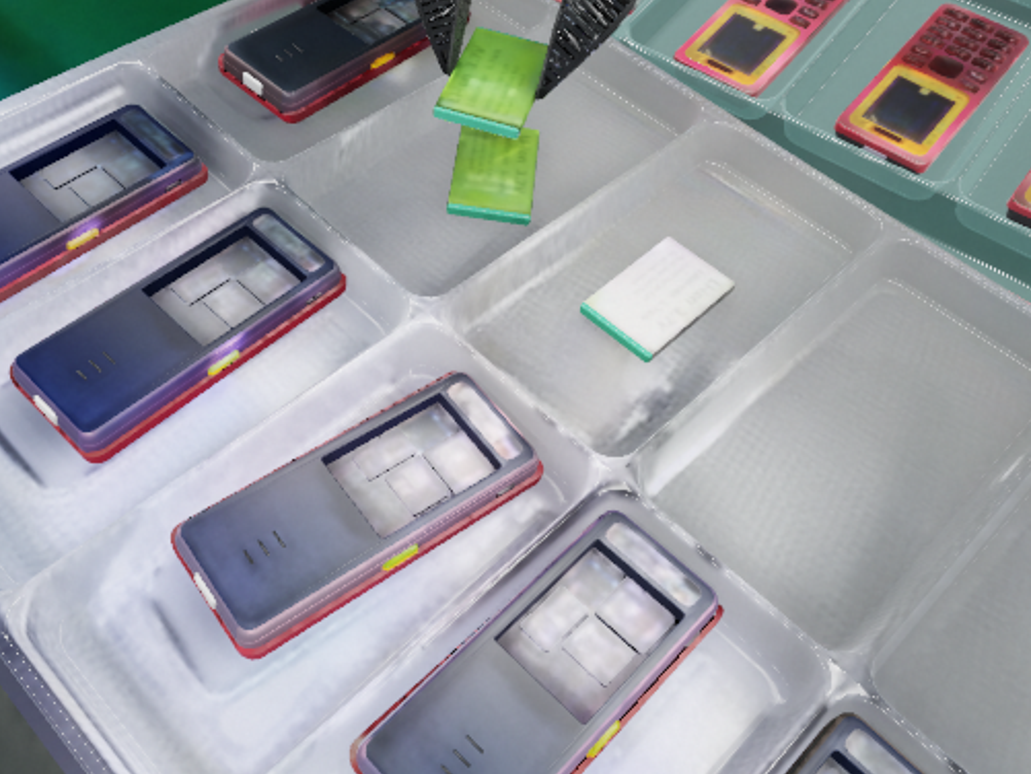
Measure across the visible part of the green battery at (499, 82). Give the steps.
Actual span ≈ 3.4 cm
Endpoints: (453, 70), (534, 92)
Span in the image = √((534 - 453)² + (92 - 70)²) = 84 px
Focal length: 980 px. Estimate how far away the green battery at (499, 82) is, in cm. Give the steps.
Depth = focal length × actual span / span in the image = 980 × 3.4 / 84 = 39.7 cm
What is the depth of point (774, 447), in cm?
35.5
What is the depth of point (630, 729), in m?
0.297
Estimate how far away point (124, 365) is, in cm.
34.0
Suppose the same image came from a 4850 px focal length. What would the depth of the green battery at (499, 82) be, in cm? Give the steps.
Depth = focal length × actual span / span in the image = 4850 × 3.4 / 84 = 196.3 cm
